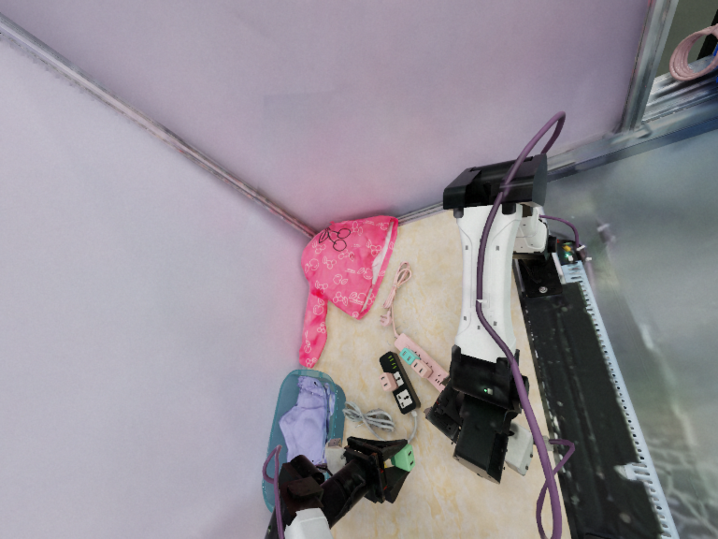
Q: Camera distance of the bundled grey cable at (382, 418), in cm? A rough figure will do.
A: About 68 cm.
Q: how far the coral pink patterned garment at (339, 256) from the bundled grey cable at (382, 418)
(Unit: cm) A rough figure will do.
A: About 55 cm.
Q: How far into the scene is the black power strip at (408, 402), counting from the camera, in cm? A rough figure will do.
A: About 65 cm.
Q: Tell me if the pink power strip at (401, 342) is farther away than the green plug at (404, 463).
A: Yes.
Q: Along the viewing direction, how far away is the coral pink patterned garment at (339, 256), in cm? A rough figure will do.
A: About 97 cm.
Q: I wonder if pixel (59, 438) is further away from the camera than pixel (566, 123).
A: No.
